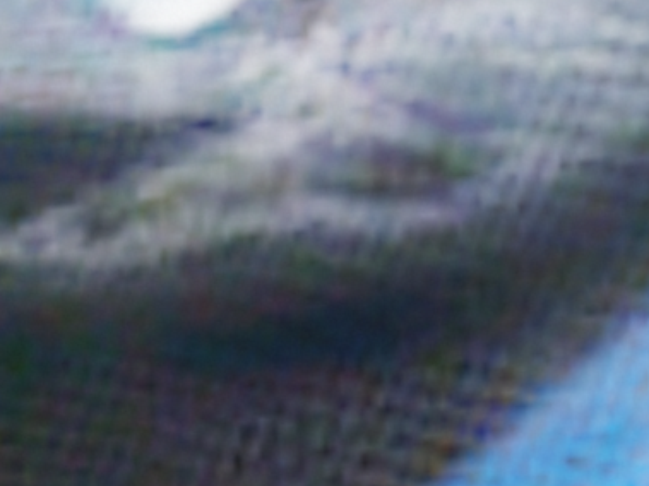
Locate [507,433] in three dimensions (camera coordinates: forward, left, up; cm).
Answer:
(9.3, -1.4, -1.5)

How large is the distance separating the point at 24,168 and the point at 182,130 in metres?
0.012

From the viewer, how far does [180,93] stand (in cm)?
9.0

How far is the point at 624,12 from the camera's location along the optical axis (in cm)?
9.2

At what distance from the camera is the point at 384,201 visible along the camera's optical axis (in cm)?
9.1

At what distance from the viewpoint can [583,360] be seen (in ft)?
0.304

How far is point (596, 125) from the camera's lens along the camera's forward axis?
9.2 centimetres

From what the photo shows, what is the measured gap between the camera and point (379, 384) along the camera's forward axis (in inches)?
3.61

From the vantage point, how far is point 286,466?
91mm

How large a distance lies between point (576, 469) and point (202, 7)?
0.150 ft

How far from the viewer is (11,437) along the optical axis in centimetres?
9.0

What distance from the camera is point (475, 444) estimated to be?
0.303ft

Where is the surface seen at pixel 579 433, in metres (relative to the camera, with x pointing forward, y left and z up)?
(0.093, -0.020, -0.015)

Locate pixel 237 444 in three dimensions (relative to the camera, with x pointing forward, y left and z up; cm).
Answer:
(9.1, 0.7, -1.5)
